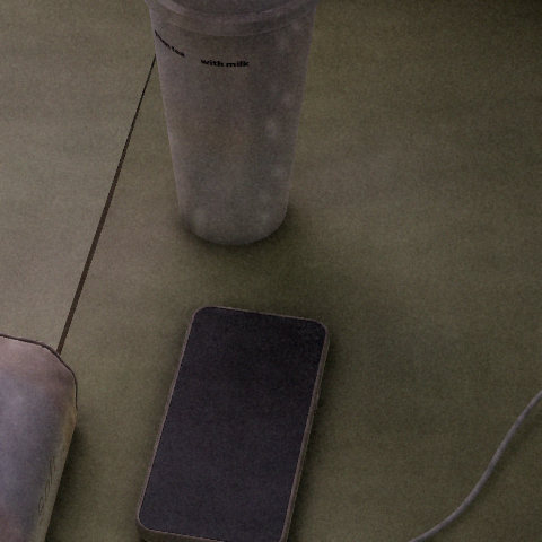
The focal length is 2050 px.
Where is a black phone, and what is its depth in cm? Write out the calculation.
Pixel: (250, 364)
Opposite edges: (163, 415), (306, 447)
Span in the image = √((306 - 163)² + (447 - 415)²) = 147 px
Physical span ≈ 7.2 cm
Depth = focal length × physical span / span in the image = 2050 × 7.2 / 147 = 100.4 cm
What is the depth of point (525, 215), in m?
1.106
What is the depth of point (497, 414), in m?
1.011
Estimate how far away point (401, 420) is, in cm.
101.1
